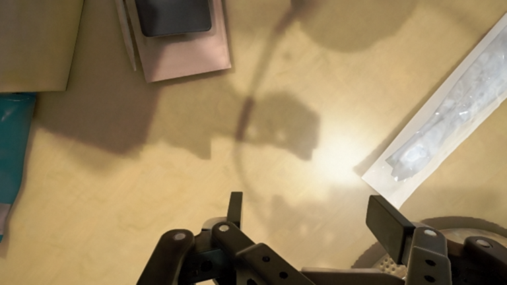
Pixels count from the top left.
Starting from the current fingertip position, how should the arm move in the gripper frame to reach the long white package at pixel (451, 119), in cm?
Right 12.3 cm, up 5.0 cm, forward 3.8 cm

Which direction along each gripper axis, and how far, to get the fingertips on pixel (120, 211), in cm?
Left 15.7 cm, down 3.8 cm, forward 5.2 cm

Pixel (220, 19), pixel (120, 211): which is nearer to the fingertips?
Pixel (220, 19)

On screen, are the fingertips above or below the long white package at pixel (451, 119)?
Below

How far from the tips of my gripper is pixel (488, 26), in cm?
About 20.4 cm

